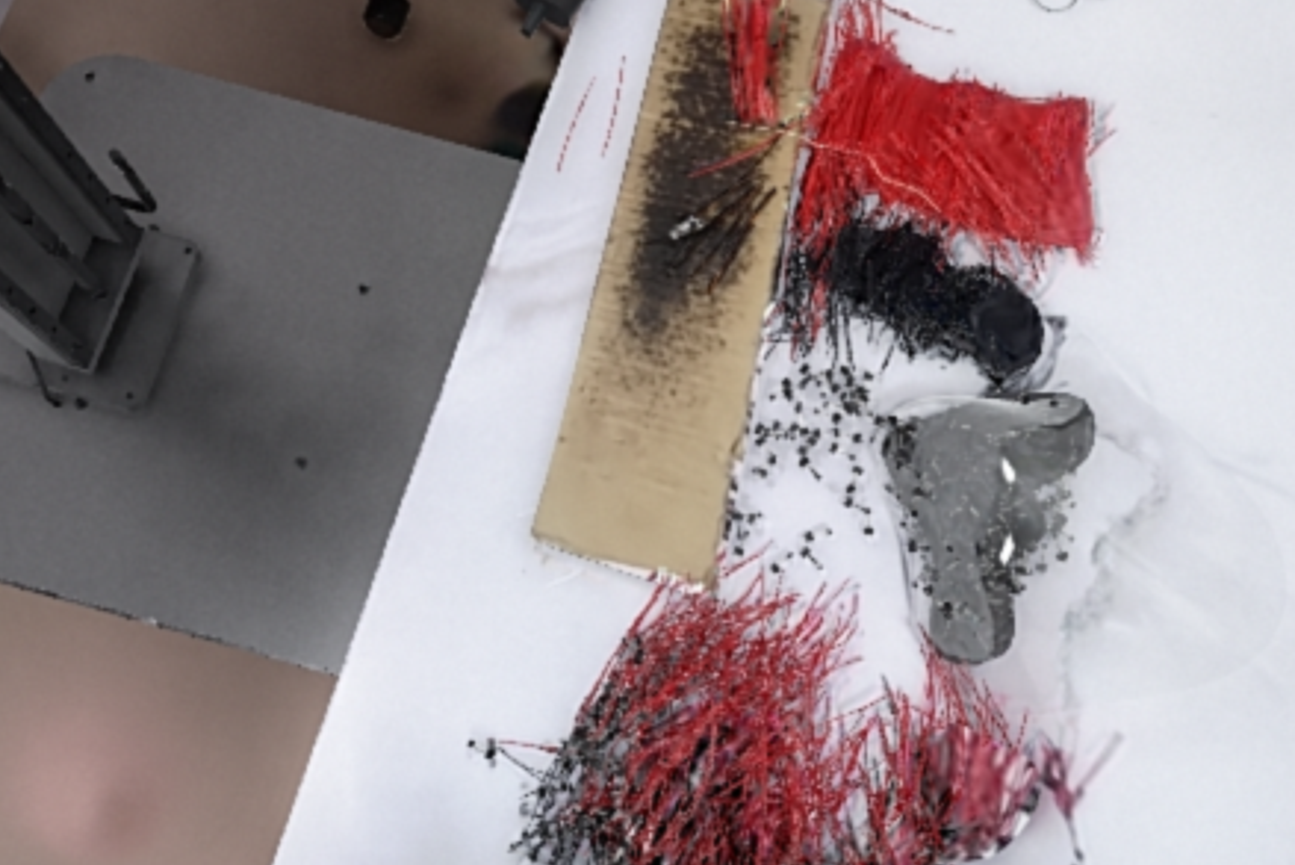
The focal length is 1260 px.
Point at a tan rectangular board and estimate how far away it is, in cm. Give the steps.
Location: (703, 352)
Edge pixels: (602, 262), (775, 297)
Span in the image = sqrt((775 - 602)**2 + (297 - 262)**2) = 177 px
Physical span ~ 11.2 cm
Distance from the camera = focal length * physical span / span in the image = 1260 * 11.2 / 177 = 79.7 cm
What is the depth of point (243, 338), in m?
1.169
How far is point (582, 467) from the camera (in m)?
0.765
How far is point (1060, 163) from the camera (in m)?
0.837
